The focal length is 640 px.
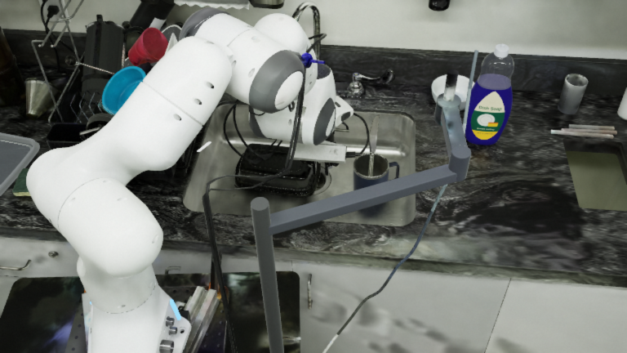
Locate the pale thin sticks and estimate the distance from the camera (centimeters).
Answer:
[600, 130], 159.3 centimeters

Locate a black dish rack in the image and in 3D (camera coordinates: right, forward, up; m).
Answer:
(65, 128), at (-0.550, 1.411, 0.106)

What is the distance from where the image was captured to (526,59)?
1.650 meters

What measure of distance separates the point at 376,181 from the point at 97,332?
0.769 metres

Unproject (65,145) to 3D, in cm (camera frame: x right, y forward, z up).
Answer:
(-53.3, 136.8, 6.6)

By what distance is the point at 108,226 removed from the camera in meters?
0.850

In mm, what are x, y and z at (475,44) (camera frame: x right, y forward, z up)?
(422, 1656, 344)

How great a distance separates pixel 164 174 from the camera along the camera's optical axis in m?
1.419

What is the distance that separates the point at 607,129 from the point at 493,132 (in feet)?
1.029

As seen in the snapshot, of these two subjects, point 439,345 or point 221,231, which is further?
point 439,345

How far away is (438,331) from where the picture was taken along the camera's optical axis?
1530mm

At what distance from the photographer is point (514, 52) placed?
5.451ft

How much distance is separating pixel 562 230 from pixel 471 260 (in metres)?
0.226

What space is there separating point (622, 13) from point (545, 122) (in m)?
0.315

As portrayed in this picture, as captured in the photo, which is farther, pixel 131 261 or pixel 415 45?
pixel 415 45

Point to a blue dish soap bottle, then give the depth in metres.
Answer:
(486, 128), 1.528 metres

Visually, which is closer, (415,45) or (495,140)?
(495,140)

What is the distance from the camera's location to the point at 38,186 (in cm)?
91.9

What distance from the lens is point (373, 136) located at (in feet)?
5.291

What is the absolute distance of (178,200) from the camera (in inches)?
57.21
